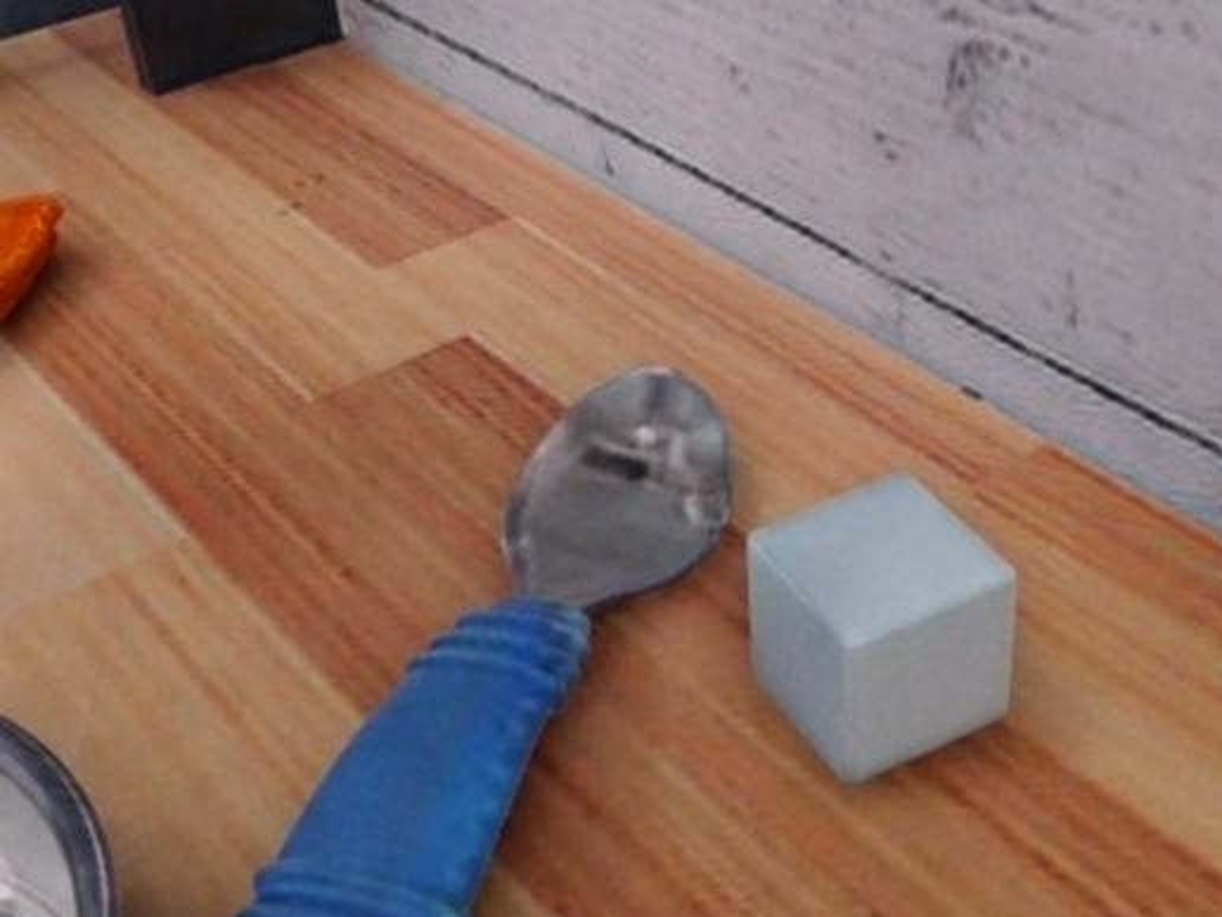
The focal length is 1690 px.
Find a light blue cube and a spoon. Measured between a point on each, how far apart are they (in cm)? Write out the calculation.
Light blue cube: at (846, 645), depth ≈ 19.0 cm
Spoon: at (363, 882), depth ≈ 17.5 cm
Difference across the image ≈ 5.6 cm
Depth difference = 19.0 − 17.5 = 1.5 cm
Straight-line distance = √(difference across the image² + depth difference²) = √(5.6² + 1.5²) = 5.8 cm
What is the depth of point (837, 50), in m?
0.262
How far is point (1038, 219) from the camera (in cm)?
24.3
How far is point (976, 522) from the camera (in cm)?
24.6
